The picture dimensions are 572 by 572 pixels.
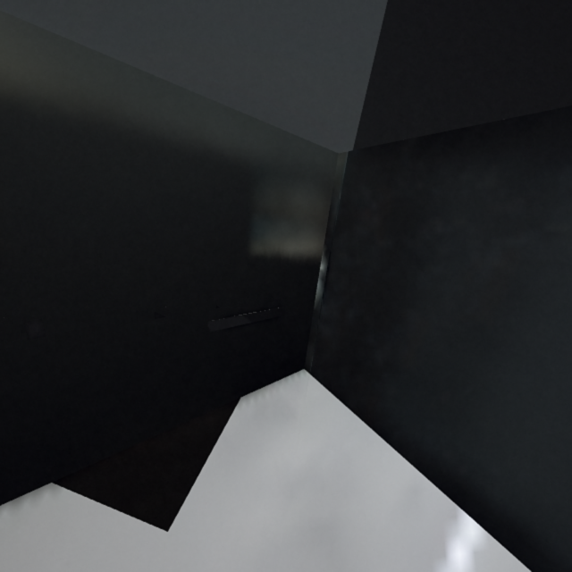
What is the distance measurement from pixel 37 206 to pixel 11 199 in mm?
79

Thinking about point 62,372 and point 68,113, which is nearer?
point 68,113

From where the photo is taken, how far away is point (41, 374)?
122.3 cm

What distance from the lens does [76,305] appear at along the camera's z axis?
1222 millimetres

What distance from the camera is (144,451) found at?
5.427ft

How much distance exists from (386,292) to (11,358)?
241.8 centimetres

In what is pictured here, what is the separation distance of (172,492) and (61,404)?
0.92 metres

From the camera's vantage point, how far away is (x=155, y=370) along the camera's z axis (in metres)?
1.61

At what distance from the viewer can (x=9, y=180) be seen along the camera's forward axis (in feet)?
3.13

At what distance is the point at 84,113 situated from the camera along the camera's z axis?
102.6 cm

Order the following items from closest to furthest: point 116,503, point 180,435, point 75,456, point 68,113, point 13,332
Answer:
point 68,113
point 13,332
point 116,503
point 75,456
point 180,435

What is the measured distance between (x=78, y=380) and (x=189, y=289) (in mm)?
849

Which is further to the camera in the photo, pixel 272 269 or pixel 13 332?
pixel 272 269

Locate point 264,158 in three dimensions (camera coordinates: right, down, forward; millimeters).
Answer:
(-166, -965, 1619)

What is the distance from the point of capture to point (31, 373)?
3.921 feet

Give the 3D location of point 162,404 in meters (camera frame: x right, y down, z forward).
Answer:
(-1.001, 0.958, 1.728)

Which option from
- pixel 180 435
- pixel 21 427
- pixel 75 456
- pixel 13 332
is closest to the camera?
pixel 13 332

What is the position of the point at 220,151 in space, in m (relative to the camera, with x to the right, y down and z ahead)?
(-0.439, -0.898, 1.426)

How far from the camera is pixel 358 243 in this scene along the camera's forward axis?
1.96m

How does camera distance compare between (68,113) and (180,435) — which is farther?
(180,435)

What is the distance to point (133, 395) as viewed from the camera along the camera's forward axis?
1.57m

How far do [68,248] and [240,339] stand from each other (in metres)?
1.33

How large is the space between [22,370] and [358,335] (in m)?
2.32
